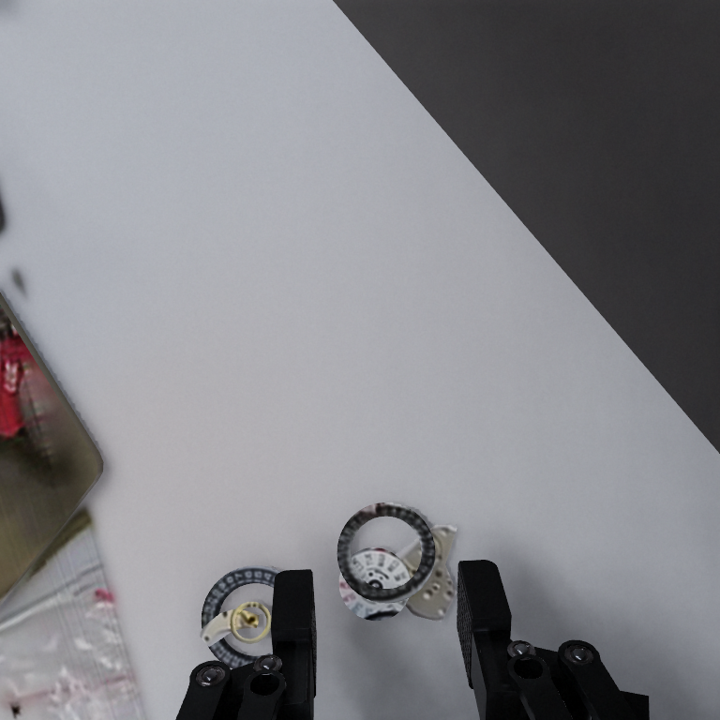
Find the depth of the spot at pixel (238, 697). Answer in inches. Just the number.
6.0

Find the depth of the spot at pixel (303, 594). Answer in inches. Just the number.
6.8

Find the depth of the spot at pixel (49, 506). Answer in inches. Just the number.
7.9

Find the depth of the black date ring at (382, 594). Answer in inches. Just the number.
7.9

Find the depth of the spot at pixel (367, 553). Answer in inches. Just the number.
8.1

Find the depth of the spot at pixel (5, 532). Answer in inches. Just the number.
7.9

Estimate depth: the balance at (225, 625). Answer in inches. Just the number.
8.0

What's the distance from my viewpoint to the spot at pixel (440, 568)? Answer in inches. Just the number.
8.1

